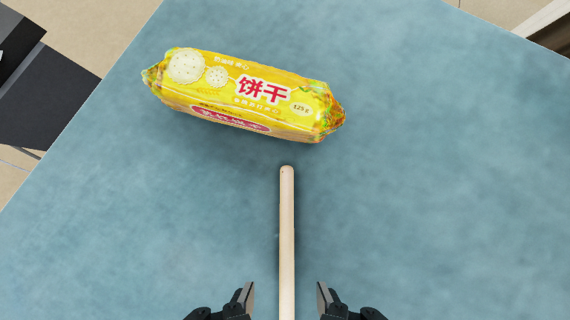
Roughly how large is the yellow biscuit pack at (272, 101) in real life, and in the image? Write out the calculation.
Real size ≈ 20.4 cm
Endpoints: (144, 69), (345, 119)
Size in pixels = √((345 − 144)² + (119 − 69)²) = 207 px
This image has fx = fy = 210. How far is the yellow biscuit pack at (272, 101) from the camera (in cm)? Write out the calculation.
Depth = focal length × real size / size in pixels = 210 × 20.4 / 207 = 20.7 cm
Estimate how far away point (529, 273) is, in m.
0.223
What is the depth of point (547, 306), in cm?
21.8
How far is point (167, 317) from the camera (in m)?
0.216
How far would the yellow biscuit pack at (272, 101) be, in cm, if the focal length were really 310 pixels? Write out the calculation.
Depth = focal length × real size / size in pixels = 310 × 20.4 / 207 = 30.6 cm
